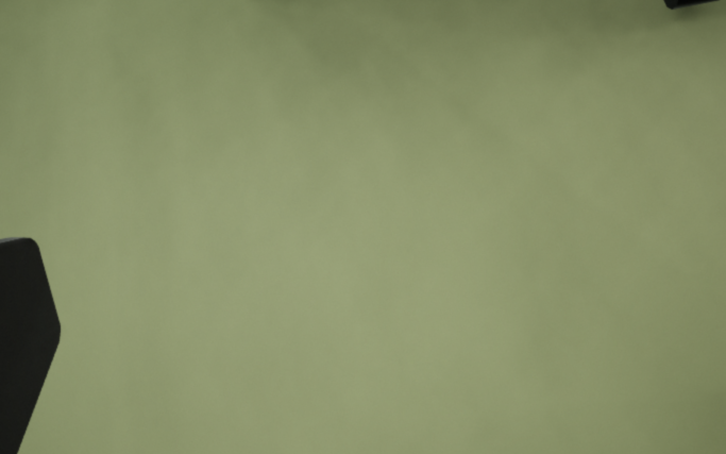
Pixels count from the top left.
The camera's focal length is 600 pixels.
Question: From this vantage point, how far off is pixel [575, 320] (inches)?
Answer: 20.8 inches

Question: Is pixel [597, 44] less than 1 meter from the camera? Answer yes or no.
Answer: yes

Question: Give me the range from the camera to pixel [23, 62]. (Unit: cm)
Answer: 73.1 centimeters

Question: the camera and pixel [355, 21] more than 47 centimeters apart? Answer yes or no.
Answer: yes

